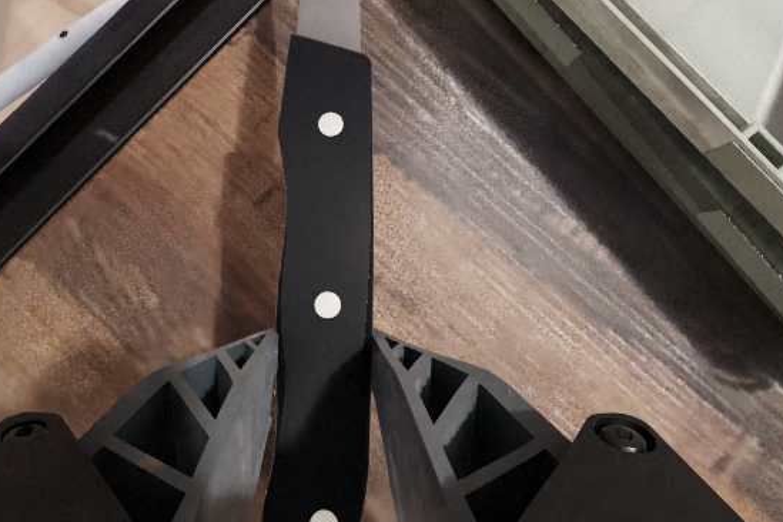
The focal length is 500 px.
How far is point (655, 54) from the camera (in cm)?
13.6
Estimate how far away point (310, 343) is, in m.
0.107
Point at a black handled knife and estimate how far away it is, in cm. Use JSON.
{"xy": [338, 298], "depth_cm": 10.8}
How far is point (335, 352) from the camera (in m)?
0.106
